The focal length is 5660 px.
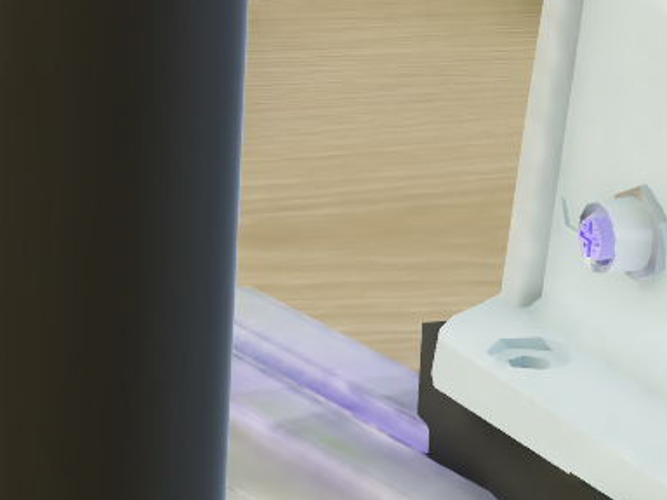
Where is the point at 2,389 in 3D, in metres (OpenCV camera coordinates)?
(-0.034, 0.015, 0.588)

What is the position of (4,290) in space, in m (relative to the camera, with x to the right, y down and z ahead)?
(-0.034, 0.004, 0.585)

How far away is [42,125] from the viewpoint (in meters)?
0.576

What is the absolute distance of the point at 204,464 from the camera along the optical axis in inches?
23.35

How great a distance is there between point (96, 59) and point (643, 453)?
0.455 meters

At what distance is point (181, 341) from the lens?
1.920 ft

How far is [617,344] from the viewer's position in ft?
3.471

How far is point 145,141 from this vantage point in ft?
1.888

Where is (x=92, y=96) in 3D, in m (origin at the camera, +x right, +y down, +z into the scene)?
(-0.024, -0.016, 0.573)

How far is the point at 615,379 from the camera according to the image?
1050mm

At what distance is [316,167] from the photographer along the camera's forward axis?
1.467 meters

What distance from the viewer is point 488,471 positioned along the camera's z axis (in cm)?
107.0

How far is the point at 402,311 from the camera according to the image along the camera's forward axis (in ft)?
4.486
